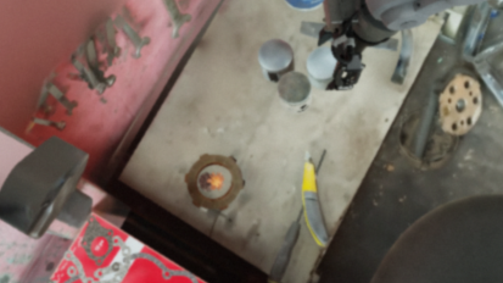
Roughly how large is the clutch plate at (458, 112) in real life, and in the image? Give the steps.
Actual span ≈ 12.0 cm
Edges: (449, 135), (470, 74)
Span in pixels = √((470 - 449)² + (135 - 74)²) = 65 px
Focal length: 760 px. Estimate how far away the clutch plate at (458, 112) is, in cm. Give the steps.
Depth = focal length · actual span / span in pixels = 760 · 12.0 / 65 = 140.3 cm
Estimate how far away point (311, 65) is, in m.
1.256
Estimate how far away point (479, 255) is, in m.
1.072
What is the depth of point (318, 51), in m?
1.261
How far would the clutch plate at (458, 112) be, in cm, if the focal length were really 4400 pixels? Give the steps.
Depth = focal length · actual span / span in pixels = 4400 · 12.0 / 65 = 812.3 cm
